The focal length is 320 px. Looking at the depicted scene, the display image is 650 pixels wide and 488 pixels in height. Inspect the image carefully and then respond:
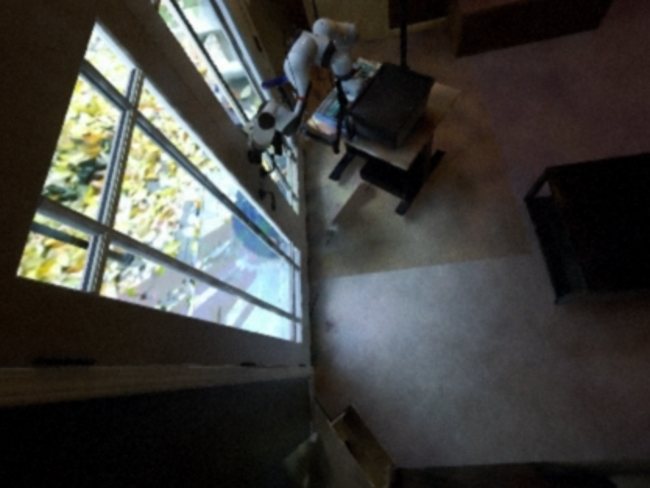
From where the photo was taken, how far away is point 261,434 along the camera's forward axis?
4.332 feet

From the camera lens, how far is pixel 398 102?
1.704 m

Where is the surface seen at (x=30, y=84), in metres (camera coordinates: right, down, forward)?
(-0.536, -0.293, 0.620)

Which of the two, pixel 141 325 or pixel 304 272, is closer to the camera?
pixel 141 325

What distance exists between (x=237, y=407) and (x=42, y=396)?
72.7cm

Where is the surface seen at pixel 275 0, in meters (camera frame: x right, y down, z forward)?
(-0.367, -1.943, 2.573)

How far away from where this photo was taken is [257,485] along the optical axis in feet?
4.055

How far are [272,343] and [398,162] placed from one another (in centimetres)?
118.4

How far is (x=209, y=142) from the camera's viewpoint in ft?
4.060

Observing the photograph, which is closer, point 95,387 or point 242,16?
point 95,387

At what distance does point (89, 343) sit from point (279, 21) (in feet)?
9.297

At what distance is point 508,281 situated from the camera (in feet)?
6.812

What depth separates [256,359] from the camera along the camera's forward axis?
1.370 m

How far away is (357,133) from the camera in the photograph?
1.907m

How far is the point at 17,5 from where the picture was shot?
62.0cm

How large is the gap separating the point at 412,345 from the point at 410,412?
0.403m

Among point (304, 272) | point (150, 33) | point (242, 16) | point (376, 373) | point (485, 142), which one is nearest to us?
point (150, 33)
